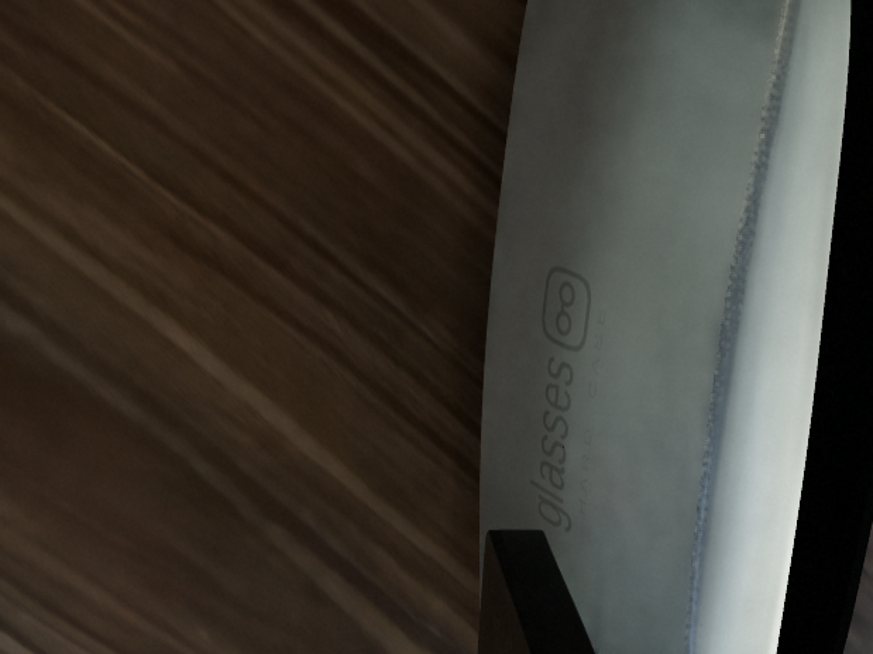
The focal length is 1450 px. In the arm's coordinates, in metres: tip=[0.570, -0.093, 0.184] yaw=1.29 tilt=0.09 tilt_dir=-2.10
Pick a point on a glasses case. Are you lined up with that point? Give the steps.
Glasses case: pixel (722, 450)
Spot straight below the gripper: (278, 332)
Offset right in the image: about 0.065 m
Offset up in the image: about 0.010 m (measured in the arm's xy plane; from this camera angle, the point appears below the landing spot)
Image right, in the arm's axes = (cos(yaw), sin(yaw)) = (cos(1.29), sin(1.29)) = (0.277, 0.961)
Image up, in the arm's axes = (-sin(yaw), cos(yaw)) = (-0.961, 0.277)
Move = offset right * image right + offset up * image up = 0.065 * (0.277, 0.961) + 0.010 * (-0.961, 0.277) = (0.008, 0.065) m
Goal = tip + move = (0.570, -0.093) + (0.008, 0.065) = (0.578, -0.028) m
Length of the move = sqrt(0.008^2 + 0.065^2) = 0.065 m
Lined up (within 0.02 m)? 0.065 >= 0.02, so no
